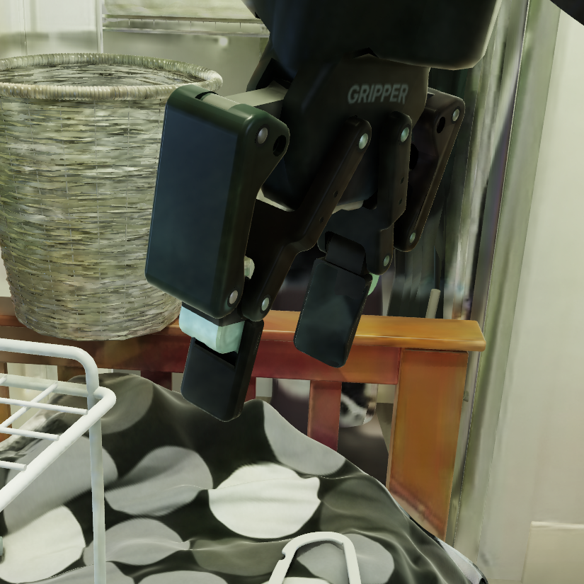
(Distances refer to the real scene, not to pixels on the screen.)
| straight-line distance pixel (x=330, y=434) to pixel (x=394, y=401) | 8.6 centimeters |
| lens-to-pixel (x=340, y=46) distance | 25.9 centimeters |
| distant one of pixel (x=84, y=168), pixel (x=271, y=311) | Pixel (x=271, y=311) |
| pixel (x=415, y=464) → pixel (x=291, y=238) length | 88.5 centimeters |
